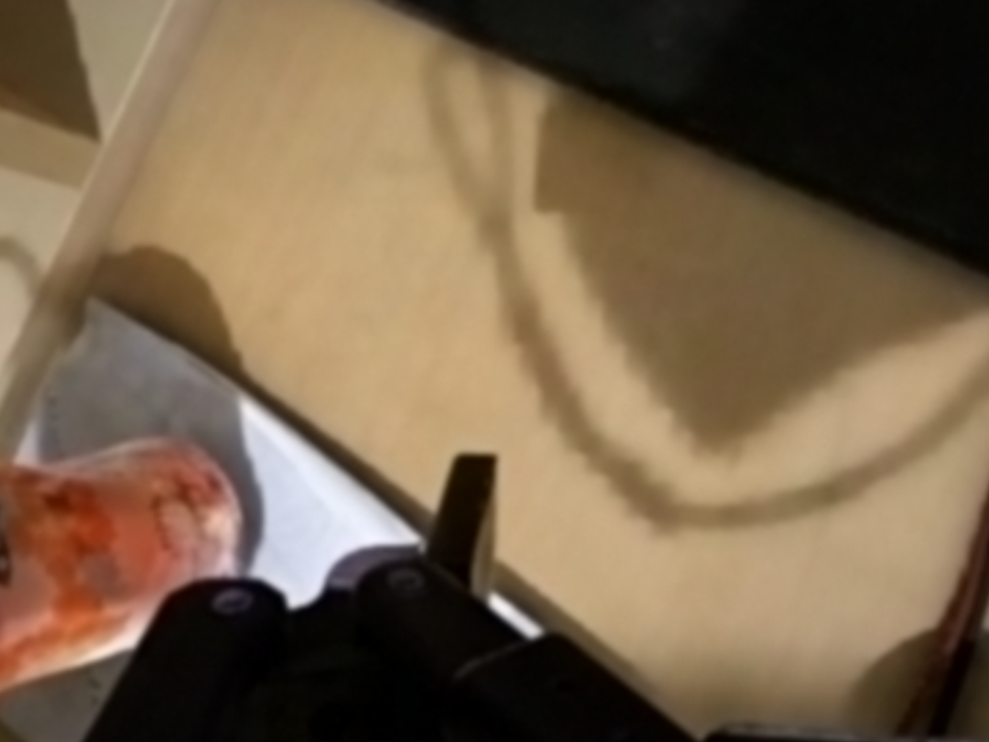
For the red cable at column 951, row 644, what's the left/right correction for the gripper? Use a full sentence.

The off-center distance of the red cable at column 951, row 644 from the gripper centerline is 2.4 inches right.

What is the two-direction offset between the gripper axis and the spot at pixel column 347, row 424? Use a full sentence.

It's 4.2 inches left and 1.9 inches down in the gripper's frame.

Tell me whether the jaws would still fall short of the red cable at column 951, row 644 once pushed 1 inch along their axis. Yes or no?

yes

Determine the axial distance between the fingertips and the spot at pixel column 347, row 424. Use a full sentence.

The approach depth from the fingertips to the spot at pixel column 347, row 424 is about 5.5 inches.

